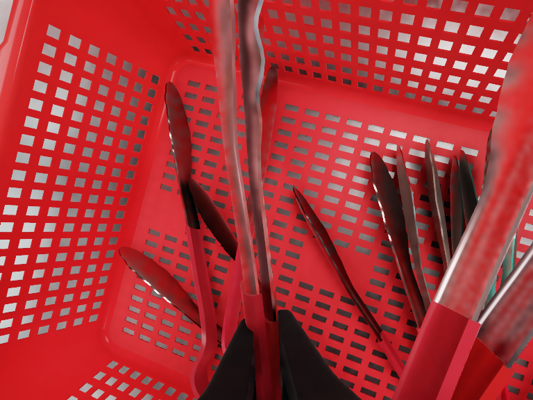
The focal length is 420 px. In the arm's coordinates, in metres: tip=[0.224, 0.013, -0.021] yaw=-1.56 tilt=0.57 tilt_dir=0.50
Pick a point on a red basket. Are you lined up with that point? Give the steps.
Red basket: pixel (157, 44)
Going straight down, the gripper lands at: (272, 325)
Error right in the picture: about -0.132 m
Error up in the picture: about 0.162 m
Picture right, in the arm's axes = (cos(yaw), sin(yaw)) = (cos(-1.56), sin(-1.56)) = (0.011, -1.000)
Picture up, in the arm's axes = (-sin(yaw), cos(yaw)) = (1.000, 0.011)
Move = error right * picture right + error up * picture up = -0.132 * (0.011, -1.000) + 0.162 * (1.000, 0.011) = (0.161, 0.134) m
Target = tip + move = (0.224, 0.013) + (0.161, 0.134) = (0.385, 0.147) m
Length of the move = sqrt(0.161^2 + 0.134^2) = 0.209 m
Lined up (within 0.02 m)? 0.209 >= 0.02, so no
